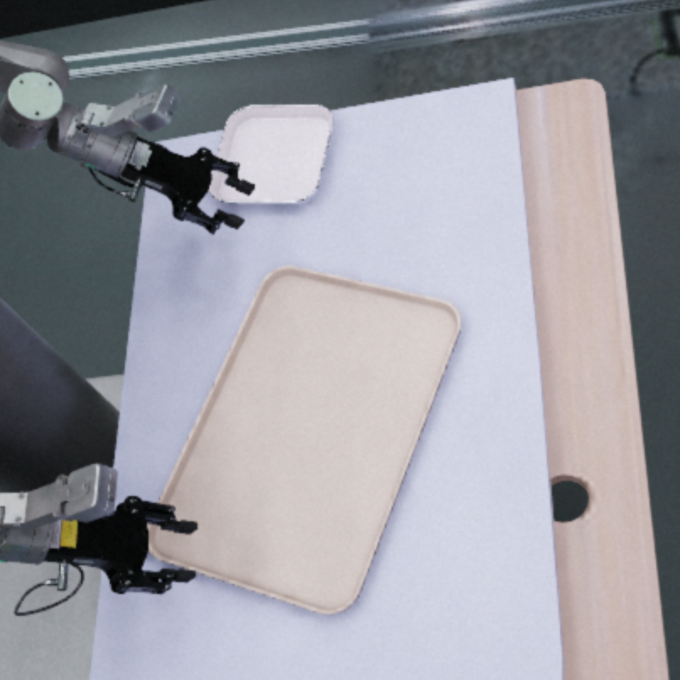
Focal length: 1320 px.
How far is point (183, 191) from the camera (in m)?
1.518
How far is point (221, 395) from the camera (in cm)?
152.8
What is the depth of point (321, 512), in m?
1.422
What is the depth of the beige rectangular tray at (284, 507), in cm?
150.5
